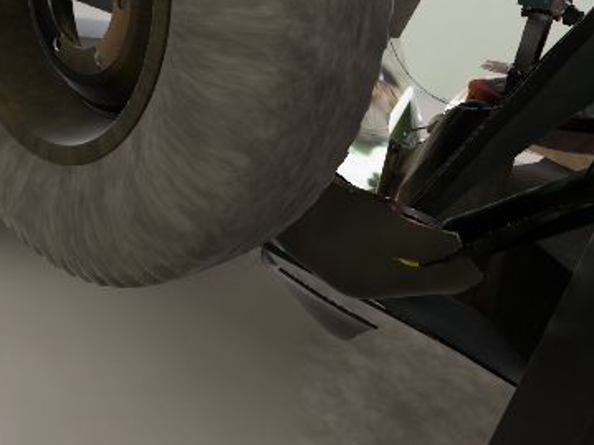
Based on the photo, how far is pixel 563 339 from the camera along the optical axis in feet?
1.390

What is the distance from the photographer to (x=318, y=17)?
47.0 centimetres

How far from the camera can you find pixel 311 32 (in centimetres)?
47.0

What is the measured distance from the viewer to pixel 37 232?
0.730m

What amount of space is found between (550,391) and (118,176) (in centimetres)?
45.6

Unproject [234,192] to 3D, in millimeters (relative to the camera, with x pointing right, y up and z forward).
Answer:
(-59, 28, 538)

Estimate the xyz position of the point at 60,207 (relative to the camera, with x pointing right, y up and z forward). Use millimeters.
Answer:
(-285, 18, 688)

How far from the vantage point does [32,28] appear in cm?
80.1

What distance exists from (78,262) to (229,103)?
0.327 meters

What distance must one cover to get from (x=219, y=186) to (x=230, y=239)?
6.8cm

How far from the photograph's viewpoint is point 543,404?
423 mm

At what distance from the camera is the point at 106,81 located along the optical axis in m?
0.688

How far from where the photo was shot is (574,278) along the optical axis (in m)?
0.436

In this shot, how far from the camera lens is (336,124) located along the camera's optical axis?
0.563m

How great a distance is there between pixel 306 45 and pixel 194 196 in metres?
0.180

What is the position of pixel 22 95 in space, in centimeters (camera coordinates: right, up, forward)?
(-37.0, 17.2, 76.4)
